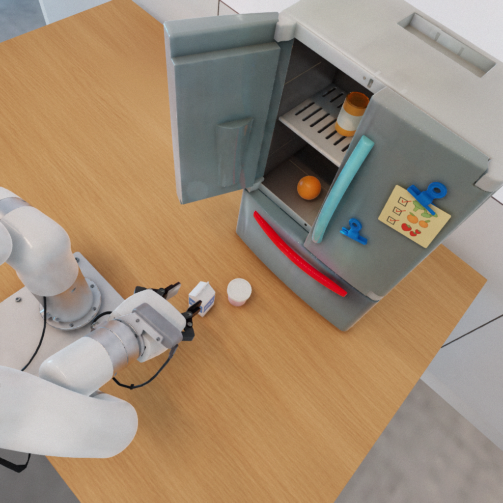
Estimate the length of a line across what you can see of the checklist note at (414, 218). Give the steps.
True size ≈ 8.2 cm
Opposite edges: (386, 202), (439, 232)
Apparent size = √((439 - 386)² + (232 - 202)²) = 61 px
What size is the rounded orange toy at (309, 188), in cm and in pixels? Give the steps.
True size ≈ 4.9 cm
Opposite edges: (309, 175), (309, 199)
Apparent size = 199 - 175 = 24 px
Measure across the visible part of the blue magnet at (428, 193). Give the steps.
True size ≈ 4.0 cm
Opposite edges: (419, 203), (440, 182)
Apparent size = √((440 - 419)² + (203 - 182)²) = 30 px
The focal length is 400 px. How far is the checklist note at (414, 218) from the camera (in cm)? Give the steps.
Distance from the camera = focal length × true size / apparent size = 400 × 8.2 / 61 = 53.8 cm
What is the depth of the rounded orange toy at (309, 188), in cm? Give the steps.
Distance from the camera = focal length × true size / apparent size = 400 × 4.9 / 24 = 81.7 cm
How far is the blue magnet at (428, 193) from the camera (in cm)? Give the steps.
Distance from the camera = focal length × true size / apparent size = 400 × 4.0 / 30 = 53.3 cm
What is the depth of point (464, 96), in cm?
53.0
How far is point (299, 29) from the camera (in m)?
0.566
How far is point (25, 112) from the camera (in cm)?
116.3
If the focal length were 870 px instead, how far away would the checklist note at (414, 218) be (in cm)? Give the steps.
Distance from the camera = focal length × true size / apparent size = 870 × 8.2 / 61 = 117.0 cm
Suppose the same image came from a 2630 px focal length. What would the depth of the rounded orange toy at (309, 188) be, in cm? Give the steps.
Distance from the camera = focal length × true size / apparent size = 2630 × 4.9 / 24 = 537.0 cm
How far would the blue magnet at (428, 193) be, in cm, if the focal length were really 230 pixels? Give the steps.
Distance from the camera = focal length × true size / apparent size = 230 × 4.0 / 30 = 30.7 cm
